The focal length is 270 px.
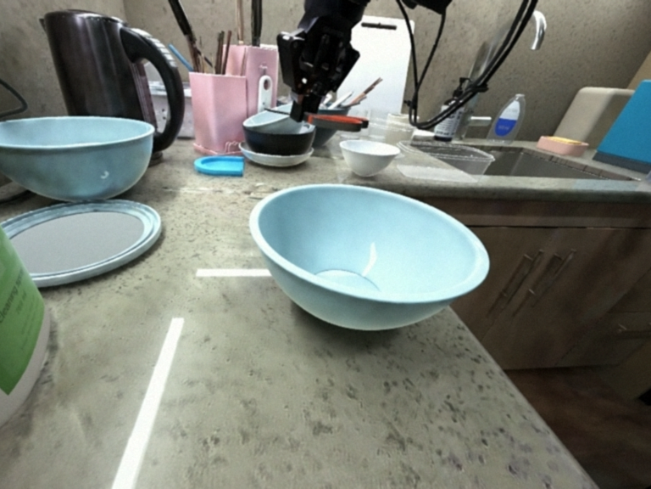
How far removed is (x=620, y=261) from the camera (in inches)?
37.42

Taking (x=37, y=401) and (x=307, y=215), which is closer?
(x=37, y=401)

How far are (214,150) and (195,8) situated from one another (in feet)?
1.88

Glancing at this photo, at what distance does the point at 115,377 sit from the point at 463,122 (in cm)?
131.8

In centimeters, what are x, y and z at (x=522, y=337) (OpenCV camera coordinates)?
(67.9, 33.2, 109.2)

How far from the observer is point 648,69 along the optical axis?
4.158ft

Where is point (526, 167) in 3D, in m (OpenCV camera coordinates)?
(0.759, -0.301, 1.197)

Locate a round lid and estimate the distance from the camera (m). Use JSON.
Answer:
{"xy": [114, 227], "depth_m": 0.303}

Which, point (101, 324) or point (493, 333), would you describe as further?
point (493, 333)

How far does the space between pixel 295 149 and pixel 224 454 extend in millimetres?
545

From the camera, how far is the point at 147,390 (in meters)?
0.16

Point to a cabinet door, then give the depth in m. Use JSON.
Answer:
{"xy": [566, 283], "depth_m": 0.963}

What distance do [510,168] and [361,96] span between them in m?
0.82

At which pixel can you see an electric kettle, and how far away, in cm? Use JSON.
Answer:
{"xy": [85, 47], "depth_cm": 37.2}

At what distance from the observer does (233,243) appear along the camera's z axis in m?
0.32

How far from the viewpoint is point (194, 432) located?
0.15 meters

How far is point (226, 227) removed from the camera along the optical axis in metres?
0.35

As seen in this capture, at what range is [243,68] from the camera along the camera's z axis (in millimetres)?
602

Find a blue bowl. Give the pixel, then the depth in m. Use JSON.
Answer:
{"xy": [89, 170], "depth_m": 0.296}

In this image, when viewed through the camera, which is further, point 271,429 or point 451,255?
point 451,255

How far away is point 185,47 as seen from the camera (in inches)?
33.04

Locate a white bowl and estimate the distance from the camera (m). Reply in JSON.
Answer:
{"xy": [372, 155], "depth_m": 0.555}
